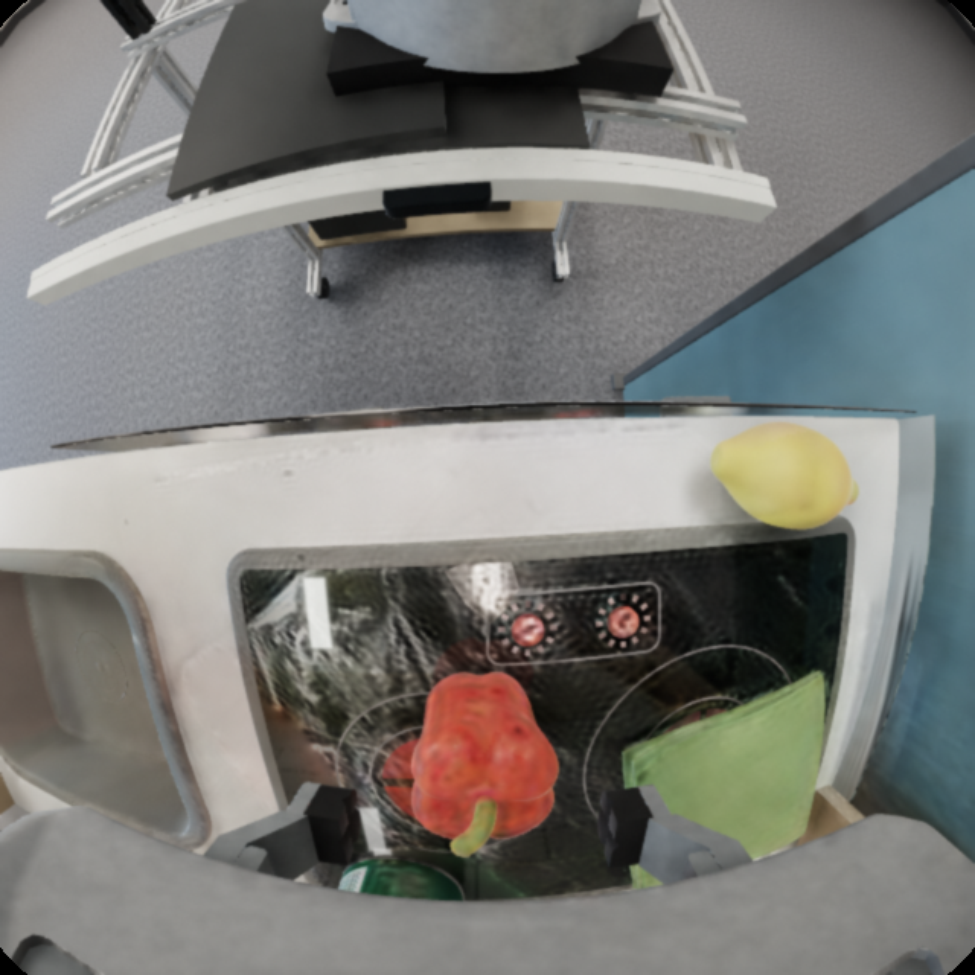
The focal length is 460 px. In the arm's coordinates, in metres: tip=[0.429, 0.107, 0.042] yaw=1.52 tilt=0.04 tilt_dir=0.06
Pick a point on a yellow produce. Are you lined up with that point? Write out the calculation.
Yellow produce: pixel (774, 463)
Where the gripper would land: (479, 789)
Error right in the image ≈ 0.099 m
Error up in the image ≈ 0.098 m
Image right, in the arm's axes = (cos(yaw), sin(yaw)) = (cos(1.52), sin(1.52)) = (0.051, 0.999)
Image up, in the arm's axes = (-sin(yaw), cos(yaw)) = (-0.999, 0.051)
Move = error right * image right + error up * image up = 0.099 * (0.051, 0.999) + 0.098 * (-0.999, 0.051) = (-0.093, 0.104) m
New position = tip + move = (0.429, 0.107) + (-0.093, 0.104) = (0.336, 0.211) m
Length of the move = sqrt((-0.093)^2 + 0.104^2) = 0.140 m
Lined up (within 0.02 m)? 0.140 >= 0.02, so no
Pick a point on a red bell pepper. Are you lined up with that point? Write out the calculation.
Red bell pepper: pixel (462, 753)
Where the gripper would land: (479, 789)
Error right in the image ≈ -0.005 m
Error up in the image ≈ 0.014 m
Image right, in the arm's axes = (cos(yaw), sin(yaw)) = (cos(1.52), sin(1.52)) = (0.051, 0.999)
Image up, in the arm's axes = (-sin(yaw), cos(yaw)) = (-0.999, 0.051)
Move = error right * image right + error up * image up = -0.005 * (0.051, 0.999) + 0.014 * (-0.999, 0.051) = (-0.014, -0.004) m
New position = tip + move = (0.429, 0.107) + (-0.014, -0.004) = (0.415, 0.103) m
Length of the move = sqrt((-0.014)^2 + (-0.004)^2) = 0.015 m
Lined up (within 0.02 m)? 0.015 < 0.02, so yes
